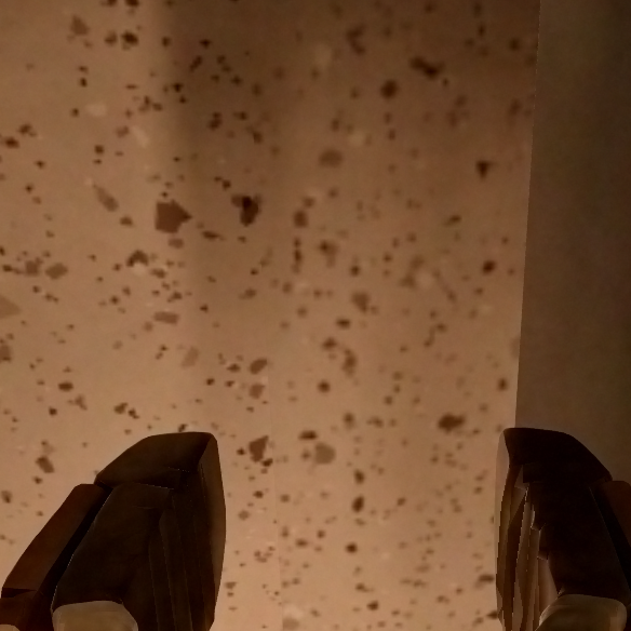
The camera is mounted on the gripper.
Camera distance of the surface at x=319, y=27?
1: 91cm
2: 144cm
3: 58cm
3
The surface at x=483, y=566 is how far from the surface at x=512, y=351?
1: 35cm
2: 18cm
2
At what distance from the camera does the surface at x=483, y=566 appear?
1: 45cm
2: 78cm
2
I want to know how far the surface at x=158, y=383 is from the camera.
1: 15cm
2: 69cm
3: 32cm
2
Quick one: depth of the surface at x=512, y=351?
1: 33cm
2: 16cm
3: 69cm
4: 143cm
3
Could you estimate how far the surface at x=237, y=157 is from the camera?
1: 61cm
2: 174cm
3: 293cm
4: 103cm
1
depth check: the surface at x=143, y=392 vs the surface at x=196, y=27, which is farther
1: the surface at x=143, y=392
2: the surface at x=196, y=27
1
